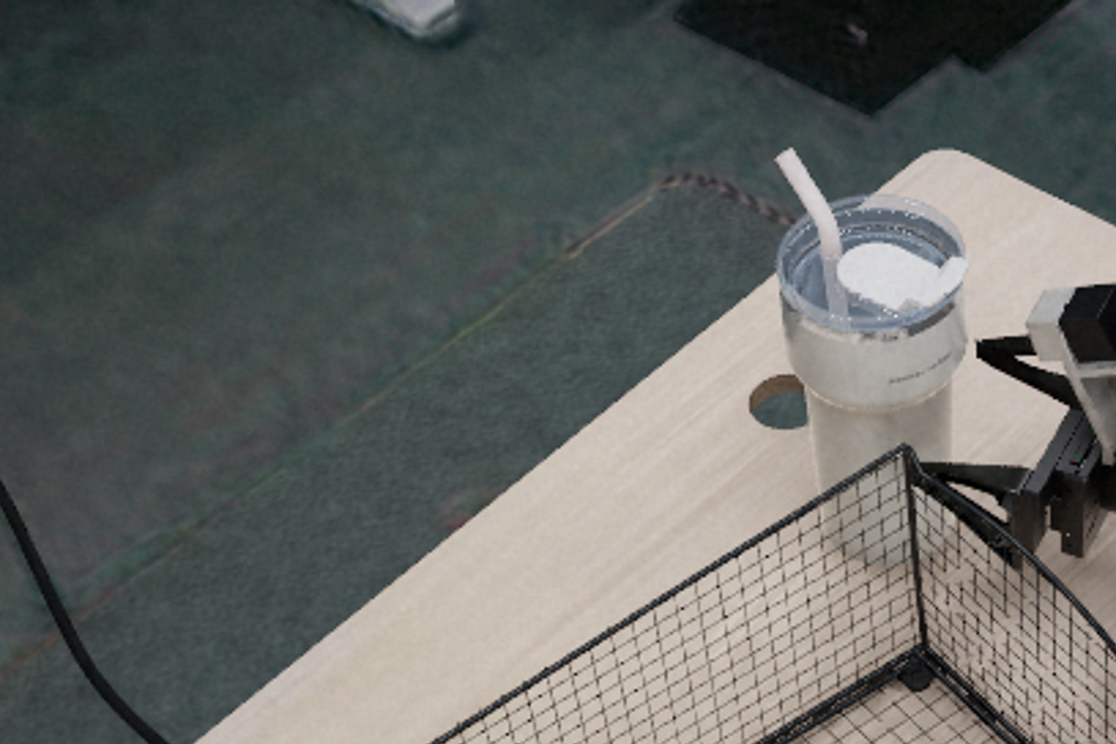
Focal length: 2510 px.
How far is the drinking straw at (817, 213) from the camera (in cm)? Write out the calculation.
True size ≈ 6.3 cm
Endpoints: (787, 150), (837, 254)
Size in pixels = sqrt((837 - 787)^2 + (254 - 150)^2) = 115 px
Depth = focal length * true size / size in pixels = 2510 * 6.3 / 115 = 137.5 cm
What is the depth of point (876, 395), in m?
1.33
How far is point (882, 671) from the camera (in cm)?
138.5
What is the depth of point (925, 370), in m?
1.33
